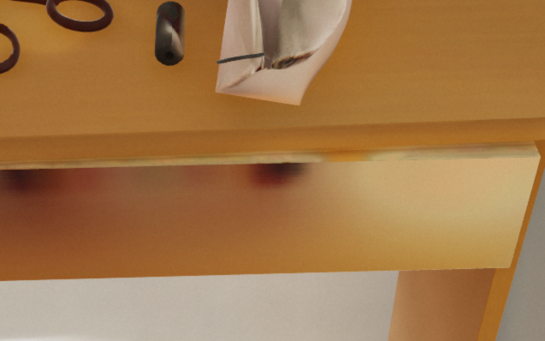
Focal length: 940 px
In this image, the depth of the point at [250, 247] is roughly 24.2 inches.
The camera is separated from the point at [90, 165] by 22.1 inches.
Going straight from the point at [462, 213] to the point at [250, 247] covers 5.4 inches.
